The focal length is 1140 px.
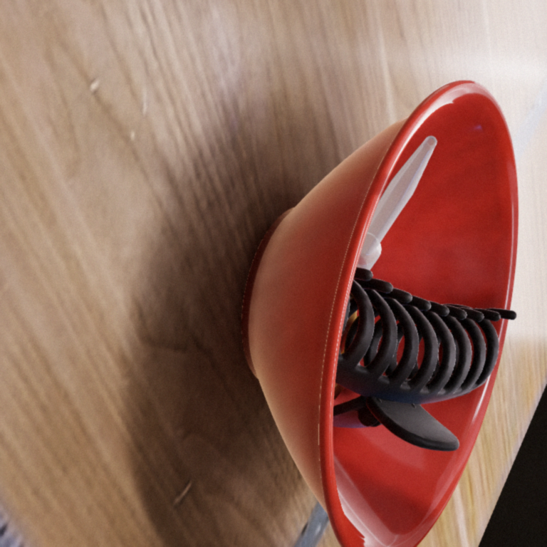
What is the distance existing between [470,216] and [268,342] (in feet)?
0.393

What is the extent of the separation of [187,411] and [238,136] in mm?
88

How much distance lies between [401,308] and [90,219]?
0.124 metres

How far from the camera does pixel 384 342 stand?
14.43 inches

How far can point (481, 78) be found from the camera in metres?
0.551

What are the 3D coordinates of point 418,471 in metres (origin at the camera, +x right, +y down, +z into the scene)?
(0.054, 0.074, 0.426)

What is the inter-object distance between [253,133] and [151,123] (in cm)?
5.7

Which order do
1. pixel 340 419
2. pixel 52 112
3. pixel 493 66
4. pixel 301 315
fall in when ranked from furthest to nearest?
1. pixel 493 66
2. pixel 340 419
3. pixel 301 315
4. pixel 52 112

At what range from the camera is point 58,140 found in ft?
0.933

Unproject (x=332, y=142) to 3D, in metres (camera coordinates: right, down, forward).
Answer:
(0.022, -0.048, 0.420)

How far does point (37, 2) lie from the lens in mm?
269

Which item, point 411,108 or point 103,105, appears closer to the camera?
point 103,105

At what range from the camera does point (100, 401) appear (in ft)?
1.052

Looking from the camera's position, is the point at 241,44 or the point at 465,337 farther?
the point at 465,337

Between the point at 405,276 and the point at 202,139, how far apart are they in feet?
0.423

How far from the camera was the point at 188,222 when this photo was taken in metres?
0.344

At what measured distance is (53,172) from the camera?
285mm

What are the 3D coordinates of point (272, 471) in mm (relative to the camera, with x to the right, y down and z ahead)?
(0, 73, 425)

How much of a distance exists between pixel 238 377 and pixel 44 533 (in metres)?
0.101

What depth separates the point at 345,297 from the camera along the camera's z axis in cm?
31.1

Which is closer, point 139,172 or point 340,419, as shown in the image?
point 139,172

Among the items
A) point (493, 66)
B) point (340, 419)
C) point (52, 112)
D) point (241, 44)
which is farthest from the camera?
point (493, 66)

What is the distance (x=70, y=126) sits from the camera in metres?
0.288
